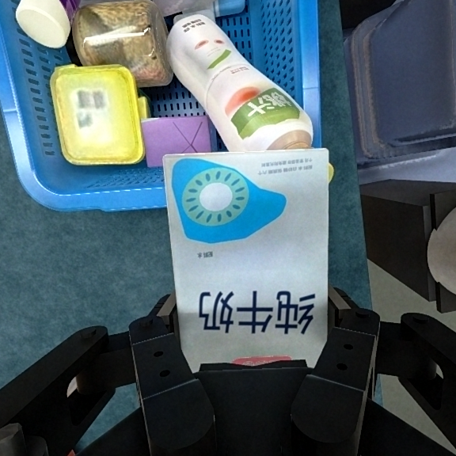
Input: The white bottle seen at x=271, y=117 is the target. How far do I shift sideways and vertically to align in cm?
Output: Translate 1.4 cm to the right and 10.5 cm up.
Input: State the lateral offset of the blue basket seen at x=68, y=182 with respect to the gripper tips. Use cm.
Output: Maybe 17.4 cm to the left.
Input: How far should the end effector advance along its axis to be level with the blue basket seen at x=68, y=182 in cm?
Output: 13.1 cm along the approach axis.
Input: Camera-to-white bottle seen at x=271, y=117 range in cm?
Output: Depth: 19.5 cm.
